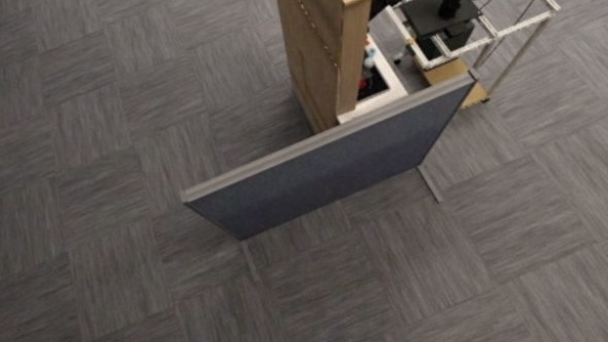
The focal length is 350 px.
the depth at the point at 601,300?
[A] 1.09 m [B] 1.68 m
[B] 1.68 m
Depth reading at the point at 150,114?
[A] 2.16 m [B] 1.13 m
[A] 2.16 m
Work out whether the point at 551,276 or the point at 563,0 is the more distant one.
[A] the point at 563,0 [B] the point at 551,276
[A] the point at 563,0
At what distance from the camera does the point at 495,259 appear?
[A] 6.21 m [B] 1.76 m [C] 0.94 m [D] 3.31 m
[B] 1.76 m
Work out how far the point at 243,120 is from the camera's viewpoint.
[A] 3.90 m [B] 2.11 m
[B] 2.11 m
